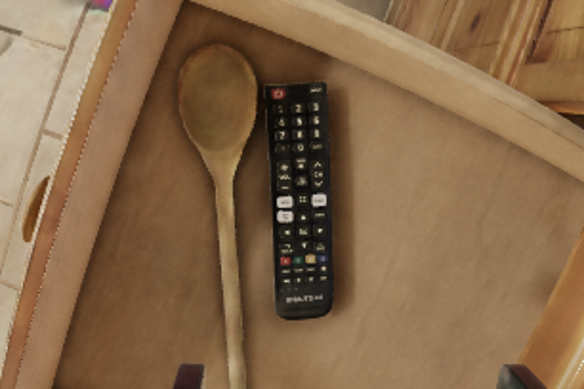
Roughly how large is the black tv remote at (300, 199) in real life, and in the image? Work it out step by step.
Actual size ≈ 16.8 cm
Endpoints: (295, 84), (307, 319)
Size in pixels = √((307 − 295)² + (319 − 84)²) = 235 px
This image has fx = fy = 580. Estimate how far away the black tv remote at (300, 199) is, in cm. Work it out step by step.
Distance = focal length × actual size / size in pixels = 580 × 16.8 / 235 = 41.5 cm
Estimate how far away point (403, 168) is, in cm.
41.7
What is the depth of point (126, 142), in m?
0.397
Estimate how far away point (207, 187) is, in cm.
41.6
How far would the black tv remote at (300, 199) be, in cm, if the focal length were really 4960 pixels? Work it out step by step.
Distance = focal length × actual size / size in pixels = 4960 × 16.8 / 235 = 354.6 cm
